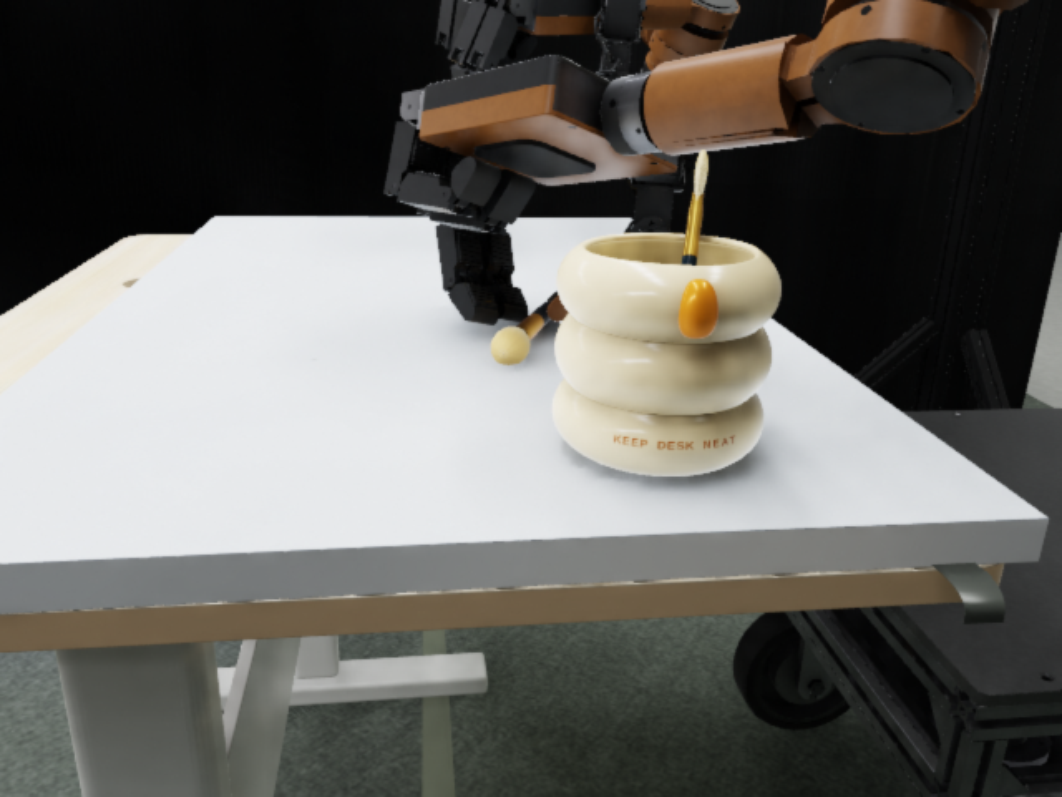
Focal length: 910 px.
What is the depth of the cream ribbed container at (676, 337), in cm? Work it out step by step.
Physical size ≈ 10.1 cm
Opposite edges: (554, 351), (771, 357)
Apparent size = √((771 − 554)² + (357 − 351)²) = 217 px
Depth = focal length × physical size / apparent size = 910 × 10.1 / 217 = 42.4 cm
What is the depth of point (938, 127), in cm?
44.2
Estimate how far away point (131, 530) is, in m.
0.37
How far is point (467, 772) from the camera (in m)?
1.11
